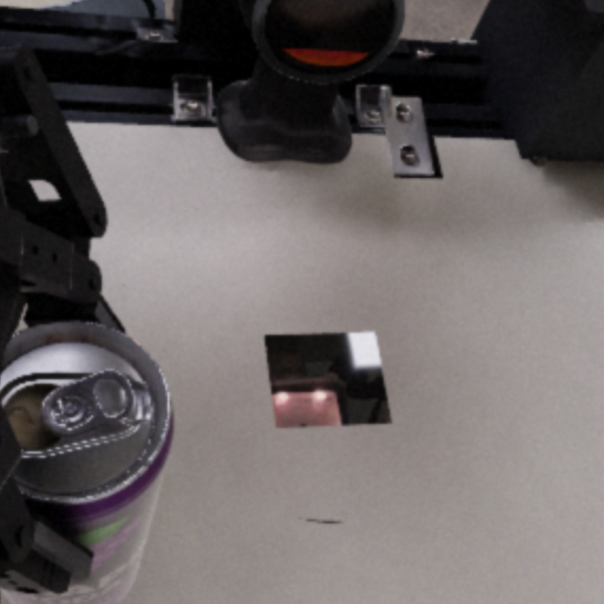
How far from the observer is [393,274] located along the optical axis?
0.548 m

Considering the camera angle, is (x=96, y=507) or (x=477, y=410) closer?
(x=96, y=507)

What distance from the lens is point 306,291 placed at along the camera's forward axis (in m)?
0.526

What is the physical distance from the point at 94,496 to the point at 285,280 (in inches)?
12.80

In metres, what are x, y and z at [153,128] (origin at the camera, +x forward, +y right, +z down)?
(0.565, -0.099, -0.116)

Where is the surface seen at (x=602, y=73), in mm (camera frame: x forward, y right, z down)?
(560, 203, -154)

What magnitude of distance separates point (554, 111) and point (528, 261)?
10.8 centimetres

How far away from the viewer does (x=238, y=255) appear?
1.733ft

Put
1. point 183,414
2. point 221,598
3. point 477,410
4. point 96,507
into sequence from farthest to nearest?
1. point 477,410
2. point 183,414
3. point 221,598
4. point 96,507

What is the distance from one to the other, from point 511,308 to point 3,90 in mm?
415

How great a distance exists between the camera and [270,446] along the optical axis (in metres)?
0.467

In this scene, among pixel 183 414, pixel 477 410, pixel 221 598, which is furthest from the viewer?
pixel 477 410

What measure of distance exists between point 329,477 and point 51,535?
0.268 meters

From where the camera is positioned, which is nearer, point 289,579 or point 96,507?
point 96,507

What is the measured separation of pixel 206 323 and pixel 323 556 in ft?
0.499

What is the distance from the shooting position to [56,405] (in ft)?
0.733

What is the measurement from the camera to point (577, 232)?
606mm

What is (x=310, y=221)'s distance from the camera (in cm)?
55.5

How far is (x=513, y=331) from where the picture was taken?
0.546 metres

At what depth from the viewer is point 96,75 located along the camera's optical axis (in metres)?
0.616

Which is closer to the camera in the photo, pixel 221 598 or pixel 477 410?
pixel 221 598

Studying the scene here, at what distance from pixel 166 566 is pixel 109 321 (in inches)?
8.51

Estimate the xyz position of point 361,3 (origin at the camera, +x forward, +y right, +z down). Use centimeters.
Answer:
(48.8, 3.5, -17.3)
